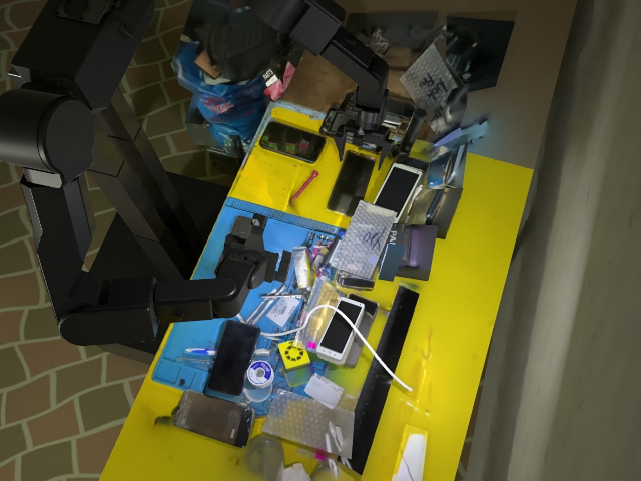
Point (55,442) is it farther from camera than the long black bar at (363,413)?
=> Yep
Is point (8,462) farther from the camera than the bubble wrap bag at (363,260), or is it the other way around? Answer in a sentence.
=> I'd go with point (8,462).
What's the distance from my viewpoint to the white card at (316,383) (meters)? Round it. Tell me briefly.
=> Approximately 1.5m.
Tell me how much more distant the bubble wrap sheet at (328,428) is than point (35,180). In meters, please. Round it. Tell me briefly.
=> Roughly 0.4m.
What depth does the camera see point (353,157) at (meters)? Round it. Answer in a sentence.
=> It's roughly 1.7m from the lens.
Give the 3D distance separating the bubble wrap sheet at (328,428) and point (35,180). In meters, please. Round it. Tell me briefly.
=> About 0.8m, straight-line.
